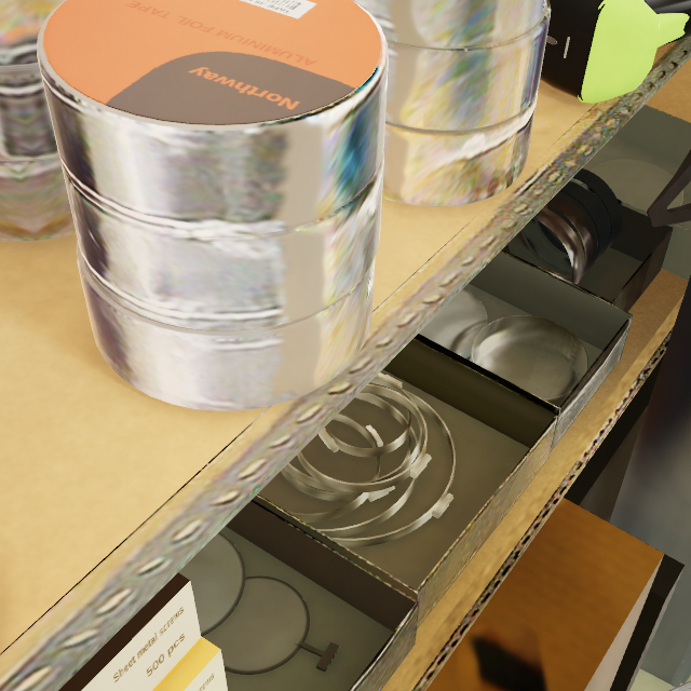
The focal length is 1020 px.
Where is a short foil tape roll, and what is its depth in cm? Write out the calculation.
Pixel: (249, 279)
Opposite edges: (79, 249), (379, 239)
Apparent size = √((379 − 79)² + (249 − 239)²) = 300 px
Actual size ≈ 12.4 cm
Distance = focal length × actual size / apparent size = 1020 × 12.4 / 300 = 42.2 cm
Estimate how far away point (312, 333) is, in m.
0.445
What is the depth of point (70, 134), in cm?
37.7
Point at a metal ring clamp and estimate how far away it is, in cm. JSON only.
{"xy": [402, 476], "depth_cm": 101.4}
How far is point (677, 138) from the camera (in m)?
1.525
